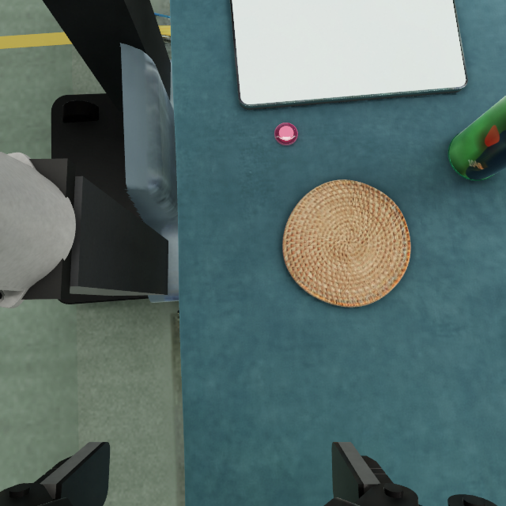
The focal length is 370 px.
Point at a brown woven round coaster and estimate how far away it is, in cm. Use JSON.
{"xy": [368, 258], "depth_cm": 45.5}
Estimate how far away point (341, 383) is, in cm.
44.3
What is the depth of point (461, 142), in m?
0.451
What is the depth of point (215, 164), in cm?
47.8
